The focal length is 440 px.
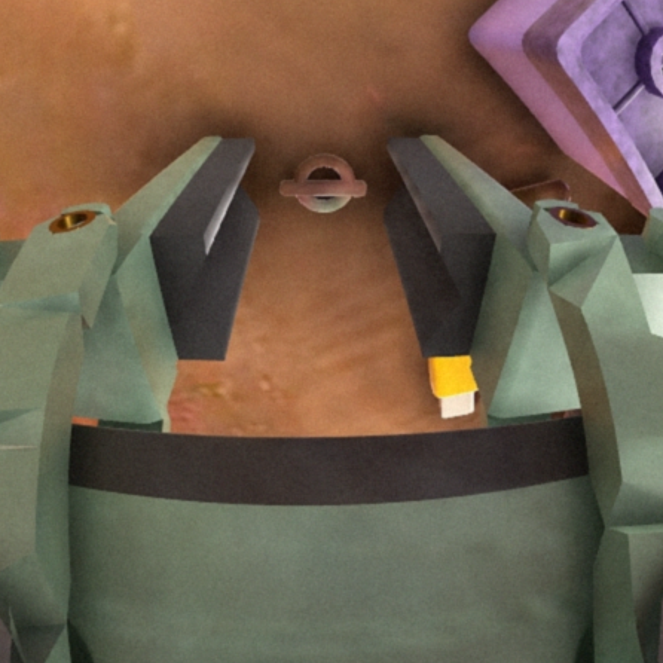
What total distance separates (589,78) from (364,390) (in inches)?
4.73

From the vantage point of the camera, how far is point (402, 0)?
0.253ft

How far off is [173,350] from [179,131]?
0.201ft

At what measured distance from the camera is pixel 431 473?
0.085 ft

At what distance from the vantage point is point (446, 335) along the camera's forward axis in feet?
0.21

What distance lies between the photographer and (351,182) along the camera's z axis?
102 millimetres

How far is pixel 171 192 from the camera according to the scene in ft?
0.21

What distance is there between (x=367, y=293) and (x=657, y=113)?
8.9 centimetres

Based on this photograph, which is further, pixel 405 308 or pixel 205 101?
pixel 405 308

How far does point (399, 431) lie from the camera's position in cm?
16.8

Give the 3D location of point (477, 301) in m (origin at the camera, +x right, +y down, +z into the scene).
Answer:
(0.021, -0.004, 0.061)

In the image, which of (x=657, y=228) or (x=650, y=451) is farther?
(x=657, y=228)

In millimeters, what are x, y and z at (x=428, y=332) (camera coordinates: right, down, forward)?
(15, 0, 66)

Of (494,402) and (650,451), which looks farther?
(494,402)

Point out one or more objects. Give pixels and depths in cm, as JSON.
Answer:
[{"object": "purple square container", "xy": [613, 31], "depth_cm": 5.2}]

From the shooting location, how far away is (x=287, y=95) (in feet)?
0.30

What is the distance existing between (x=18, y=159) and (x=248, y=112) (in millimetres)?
69

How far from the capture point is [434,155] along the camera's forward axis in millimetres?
82
